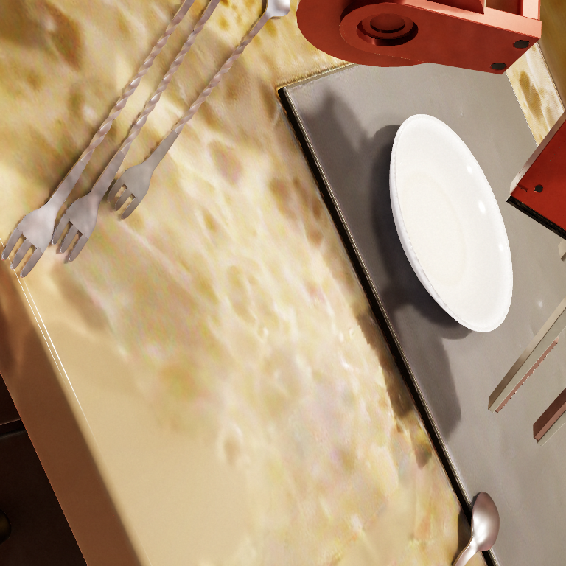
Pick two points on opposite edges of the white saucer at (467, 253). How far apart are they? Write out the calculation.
Actual size ≈ 15.8 cm
Edge pixels: (413, 115), (485, 332)
Apparent size = √((485 - 413)² + (332 - 115)²) = 229 px
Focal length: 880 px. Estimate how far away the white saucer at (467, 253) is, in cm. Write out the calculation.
Depth = focal length × actual size / apparent size = 880 × 15.8 / 229 = 60.7 cm
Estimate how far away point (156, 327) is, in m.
0.413
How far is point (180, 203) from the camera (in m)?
0.450
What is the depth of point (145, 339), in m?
0.406
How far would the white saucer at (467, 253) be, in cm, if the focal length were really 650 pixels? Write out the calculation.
Depth = focal length × actual size / apparent size = 650 × 15.8 / 229 = 44.8 cm
